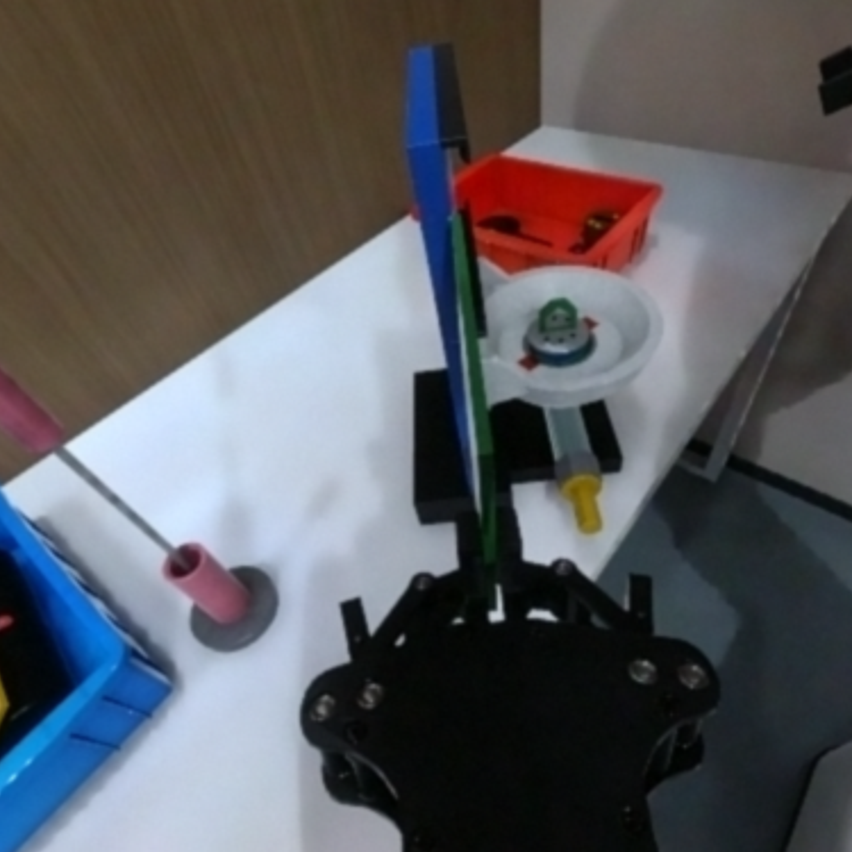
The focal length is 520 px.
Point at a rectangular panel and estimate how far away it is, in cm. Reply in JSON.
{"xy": [475, 398], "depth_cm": 13.8}
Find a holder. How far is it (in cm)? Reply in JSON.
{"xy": [219, 610], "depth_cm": 35.8}
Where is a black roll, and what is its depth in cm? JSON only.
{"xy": [1, 578], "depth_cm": 38.8}
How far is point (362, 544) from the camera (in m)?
0.417
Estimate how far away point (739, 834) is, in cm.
75.9
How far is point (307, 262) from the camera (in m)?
0.673
